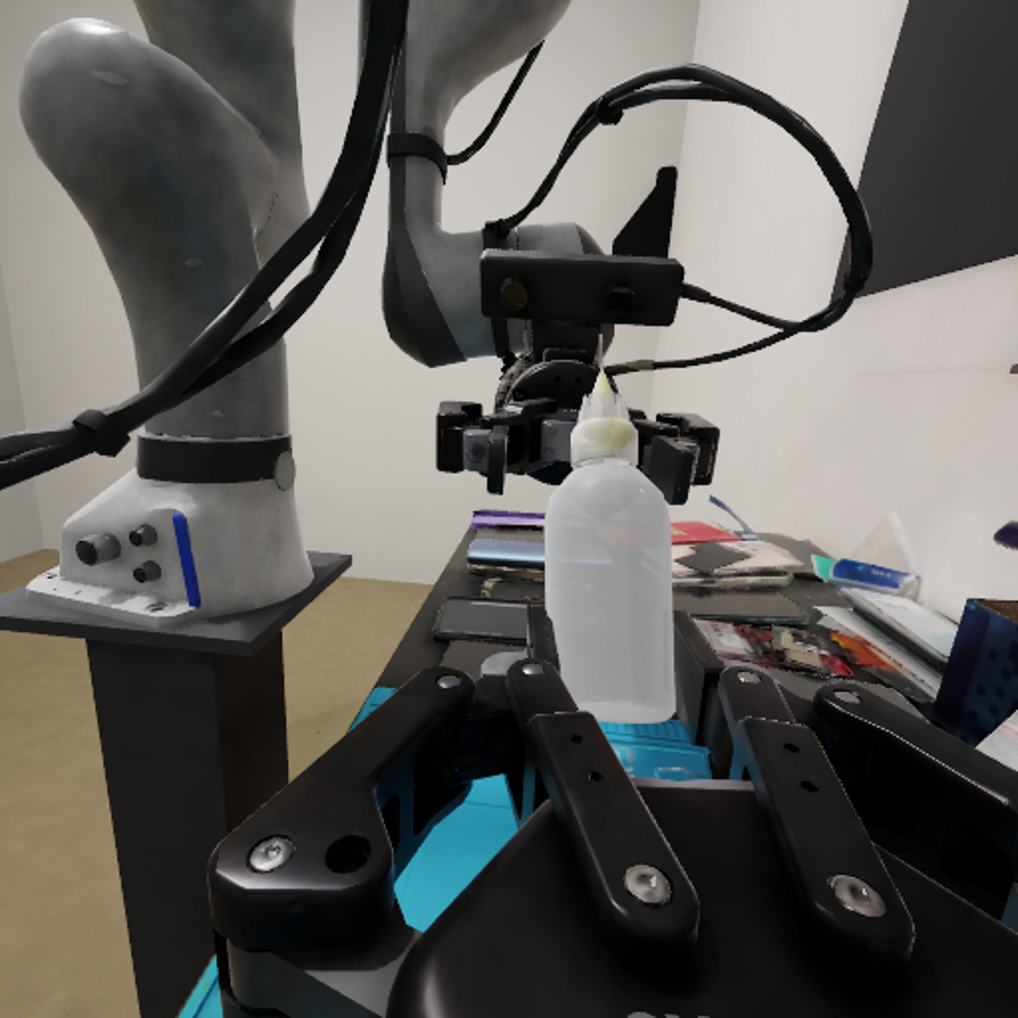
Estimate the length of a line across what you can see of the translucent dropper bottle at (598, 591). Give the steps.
Physical size ≈ 3.5 cm
Edges: (544, 593), (671, 590)
Apparent size = √((671 − 544)² + (593 − 590)²) = 127 px
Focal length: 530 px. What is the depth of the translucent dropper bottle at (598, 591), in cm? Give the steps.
Depth = focal length × physical size / apparent size = 530 × 3.5 / 127 = 14.6 cm
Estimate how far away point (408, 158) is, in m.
0.39
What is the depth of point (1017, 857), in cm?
8.1
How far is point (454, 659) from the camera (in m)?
0.41
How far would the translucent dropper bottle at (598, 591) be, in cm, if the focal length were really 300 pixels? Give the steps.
Depth = focal length × physical size / apparent size = 300 × 3.5 / 127 = 8.3 cm
